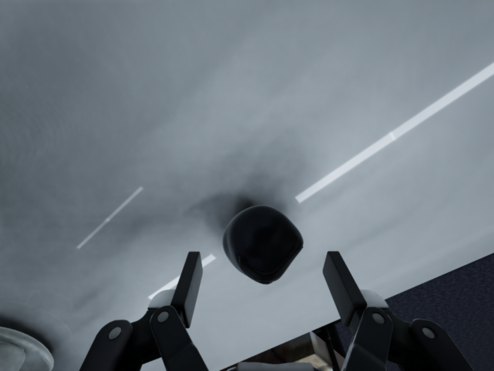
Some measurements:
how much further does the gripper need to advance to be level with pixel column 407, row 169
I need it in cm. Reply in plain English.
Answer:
The fingertips would come level with pixel column 407, row 169 after a forward move of 3.0 cm.
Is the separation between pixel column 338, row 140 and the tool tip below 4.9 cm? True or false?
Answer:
False.
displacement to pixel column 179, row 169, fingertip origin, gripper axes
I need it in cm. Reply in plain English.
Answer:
In gripper coordinates, the offset from the fingertips to pixel column 179, row 169 is 6.3 cm left, 5.1 cm up and 3.0 cm forward.
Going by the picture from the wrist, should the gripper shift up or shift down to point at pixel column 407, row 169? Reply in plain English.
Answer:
Per the wrist feed, pointing the jaws at pixel column 407, row 169 needs a move up.
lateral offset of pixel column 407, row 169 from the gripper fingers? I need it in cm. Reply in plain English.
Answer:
Measured left/right from the fingertips, pixel column 407, row 169 sits 11.2 cm right.
